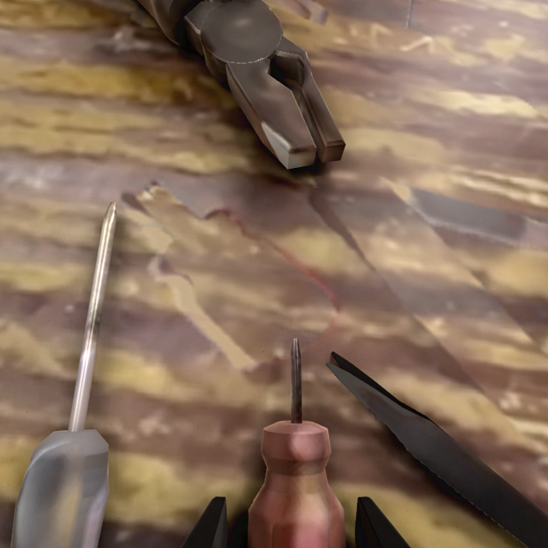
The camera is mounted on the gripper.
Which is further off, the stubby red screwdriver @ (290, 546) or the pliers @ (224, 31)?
the pliers
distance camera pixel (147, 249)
11.5 cm
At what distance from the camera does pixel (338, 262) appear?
11.5 cm
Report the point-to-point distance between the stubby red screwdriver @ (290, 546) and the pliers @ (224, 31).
15.2 cm
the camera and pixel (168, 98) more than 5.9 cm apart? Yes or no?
yes
